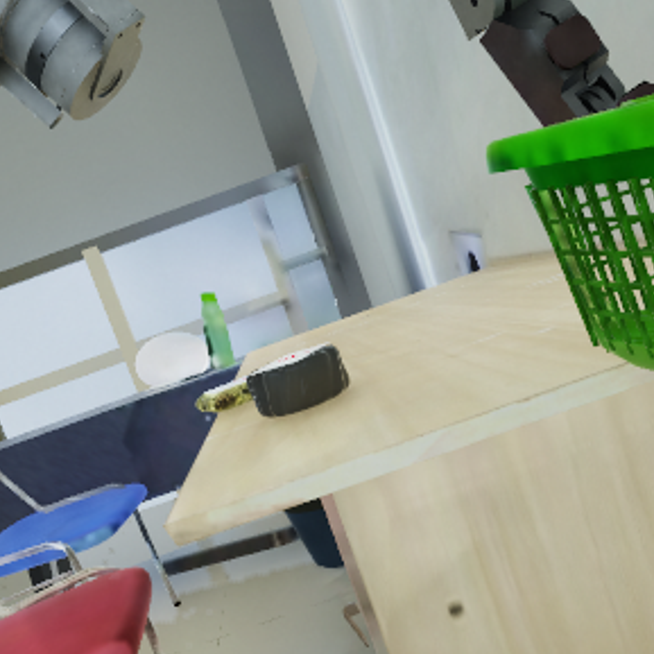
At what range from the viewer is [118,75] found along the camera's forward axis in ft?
1.888

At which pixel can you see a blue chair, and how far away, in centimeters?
(55, 544), 155.6 centimeters

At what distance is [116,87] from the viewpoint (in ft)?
1.909

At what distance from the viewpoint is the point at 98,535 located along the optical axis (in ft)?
5.314

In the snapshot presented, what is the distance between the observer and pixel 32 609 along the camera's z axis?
114.9cm

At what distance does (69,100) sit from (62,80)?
0.050 feet

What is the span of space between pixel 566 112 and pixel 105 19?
0.336 m

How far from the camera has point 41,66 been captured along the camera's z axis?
0.527m

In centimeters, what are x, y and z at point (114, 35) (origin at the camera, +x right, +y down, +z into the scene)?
(-15.7, -20.9, 50.8)

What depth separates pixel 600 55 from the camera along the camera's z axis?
0.371 metres

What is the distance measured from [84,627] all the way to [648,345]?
981 mm

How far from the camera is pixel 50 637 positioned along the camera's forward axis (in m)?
0.985

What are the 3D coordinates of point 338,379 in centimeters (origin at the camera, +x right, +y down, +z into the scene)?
(0.8, 4.8, 58.5)

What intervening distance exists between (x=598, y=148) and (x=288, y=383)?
0.379m

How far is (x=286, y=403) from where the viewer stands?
0.568 meters
